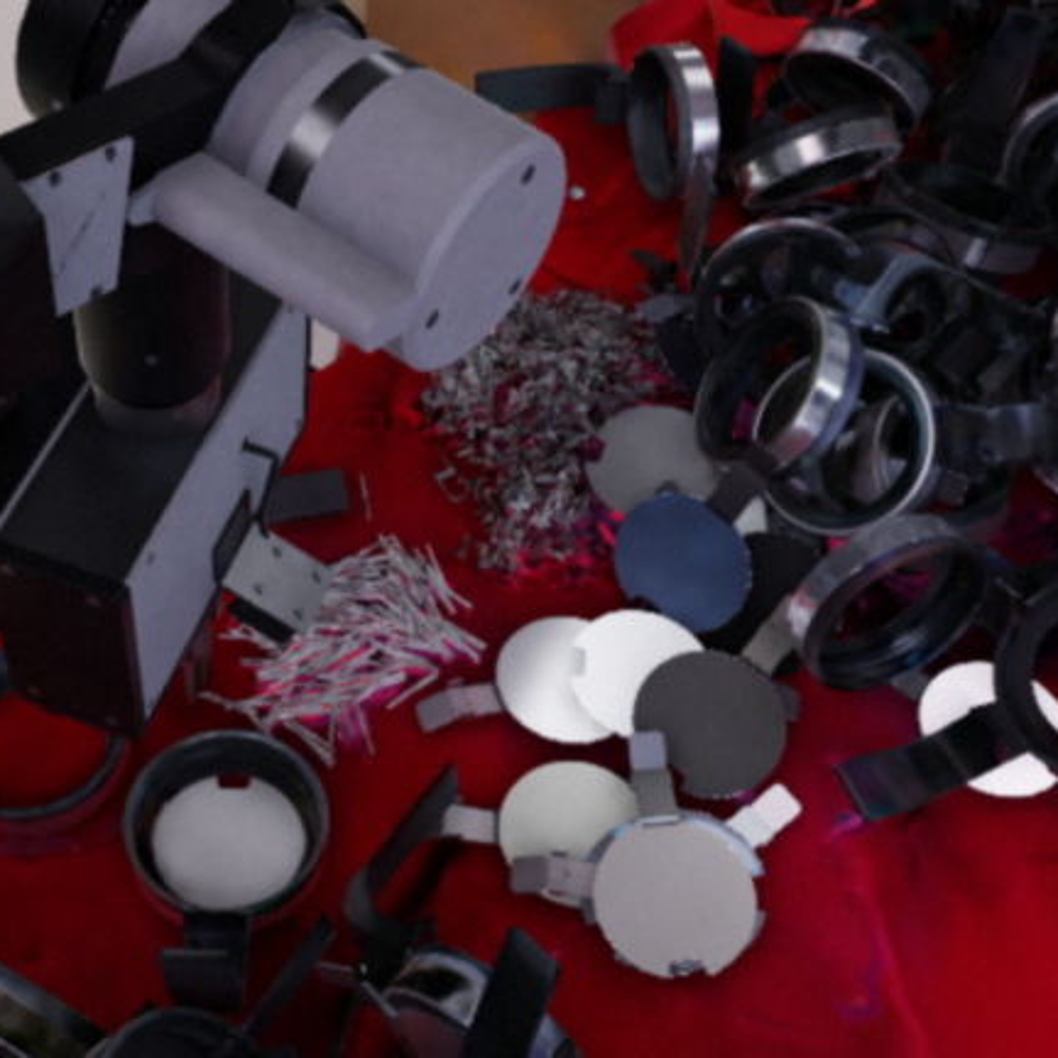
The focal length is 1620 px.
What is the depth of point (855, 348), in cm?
60.1
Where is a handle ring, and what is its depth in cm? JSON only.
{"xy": [912, 84], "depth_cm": 75.3}
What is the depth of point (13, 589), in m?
0.46
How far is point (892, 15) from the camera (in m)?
0.80
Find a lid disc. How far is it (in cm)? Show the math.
Location: (679, 877)
Edges: (592, 903), (709, 830)
Span in the image = sqrt((709 - 592)**2 + (903 - 830)**2) = 138 px
Physical span ~ 5.0 cm
Depth = focal length * physical span / span in the image = 1620 * 5.0 / 138 = 58.7 cm
